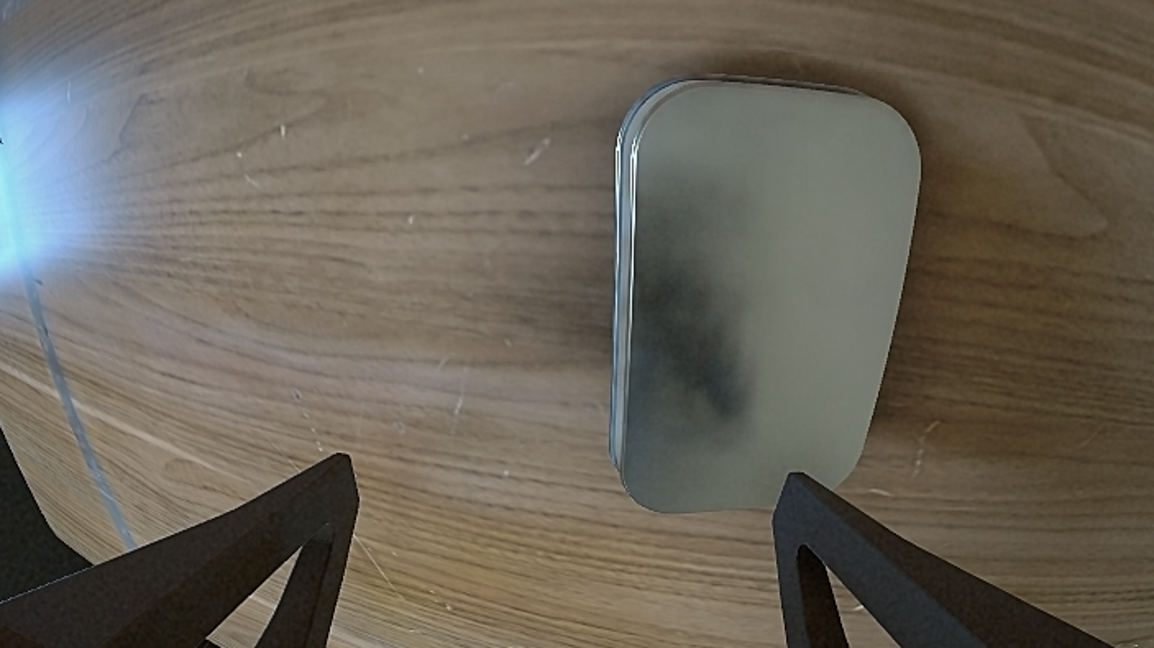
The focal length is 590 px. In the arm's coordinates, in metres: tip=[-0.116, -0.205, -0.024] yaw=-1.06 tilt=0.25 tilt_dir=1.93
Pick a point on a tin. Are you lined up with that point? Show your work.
Tin: at (705, 309)
Going straight down, the gripper lands at: (621, 364)
Error right in the picture ≈ 0.019 m
Error up in the picture ≈ 0.034 m
Picture right, in the arm's axes = (cos(yaw), sin(yaw)) = (cos(-1.06), sin(-1.06)) = (0.489, -0.872)
Picture up, in the arm's axes = (-sin(yaw), cos(yaw)) = (0.872, 0.489)
Move = error right × picture right + error up × picture up = 0.019 × (0.489, -0.872) + 0.034 × (0.872, 0.489) = (0.039, 0.000) m
New position = tip + move = (-0.116, -0.205) + (0.039, 0.000) = (-0.077, -0.205) m
Distance to move = √(0.039² + 0.000²) = 0.039 m
Lined up (within 0.02 m)? 0.039 ≥ 0.02, so no
